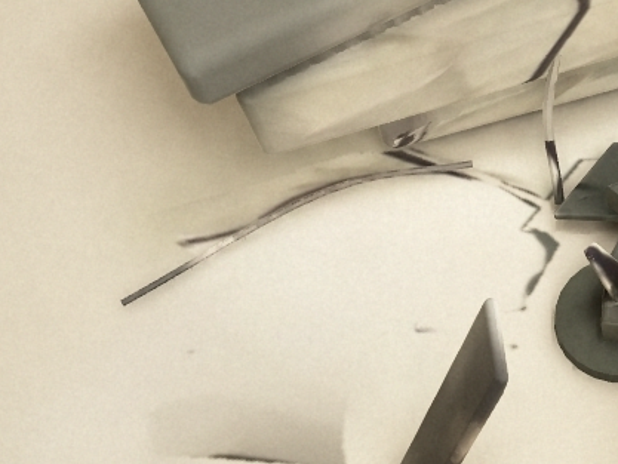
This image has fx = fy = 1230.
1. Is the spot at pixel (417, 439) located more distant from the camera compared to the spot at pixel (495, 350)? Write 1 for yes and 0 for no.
1
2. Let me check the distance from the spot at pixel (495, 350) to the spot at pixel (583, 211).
approximately 19.1cm
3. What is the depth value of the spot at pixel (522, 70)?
approximately 61.7cm
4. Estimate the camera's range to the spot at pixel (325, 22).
approximately 58.1cm
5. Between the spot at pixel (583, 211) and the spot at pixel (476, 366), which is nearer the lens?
the spot at pixel (476, 366)
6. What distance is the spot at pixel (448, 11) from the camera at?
approximately 59.8cm
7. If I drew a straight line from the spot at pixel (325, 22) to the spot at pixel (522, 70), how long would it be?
approximately 10.7cm
